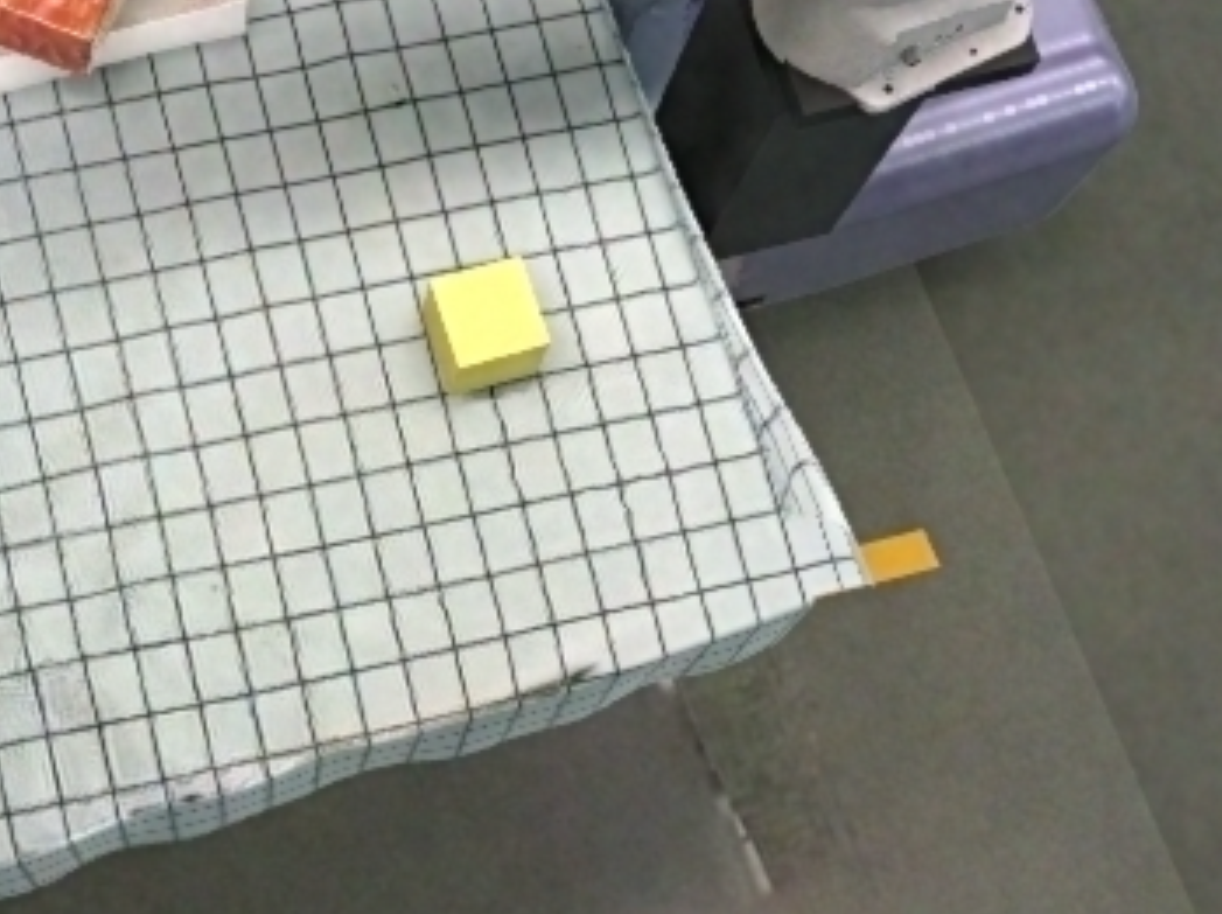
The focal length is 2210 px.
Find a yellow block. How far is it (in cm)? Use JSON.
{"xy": [470, 327], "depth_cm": 158.5}
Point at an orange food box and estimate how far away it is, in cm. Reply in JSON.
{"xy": [85, 1], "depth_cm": 158.5}
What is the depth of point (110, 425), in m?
1.60
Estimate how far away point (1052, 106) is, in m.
2.15
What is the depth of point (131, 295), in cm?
163.5
